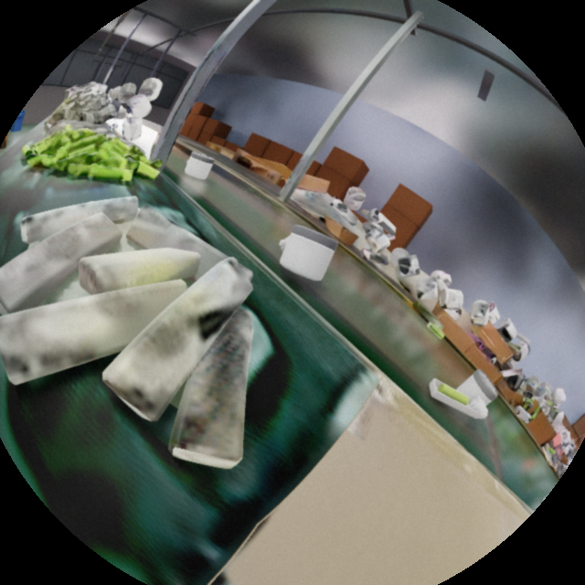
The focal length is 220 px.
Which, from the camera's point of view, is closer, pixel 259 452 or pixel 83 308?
pixel 83 308

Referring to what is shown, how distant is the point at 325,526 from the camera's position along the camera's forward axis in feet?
0.207

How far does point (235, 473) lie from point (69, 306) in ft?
0.324

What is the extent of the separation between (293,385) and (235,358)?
0.152ft

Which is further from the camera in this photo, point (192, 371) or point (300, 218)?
point (300, 218)

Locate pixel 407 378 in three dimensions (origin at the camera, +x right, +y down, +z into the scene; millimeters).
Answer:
(135, 101, 227)

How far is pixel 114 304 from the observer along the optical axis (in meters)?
0.077

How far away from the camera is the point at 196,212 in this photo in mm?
265

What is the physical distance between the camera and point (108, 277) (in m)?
0.078

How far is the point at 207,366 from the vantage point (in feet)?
0.313

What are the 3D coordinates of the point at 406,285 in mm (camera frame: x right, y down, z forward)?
(351, -21, 634)

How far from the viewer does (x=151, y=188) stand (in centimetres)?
25.1

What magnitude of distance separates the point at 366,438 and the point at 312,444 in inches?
1.70

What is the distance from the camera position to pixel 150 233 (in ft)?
0.447

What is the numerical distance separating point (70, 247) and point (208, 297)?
94mm

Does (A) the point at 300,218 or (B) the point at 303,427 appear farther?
(A) the point at 300,218

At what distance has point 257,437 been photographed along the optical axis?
93mm

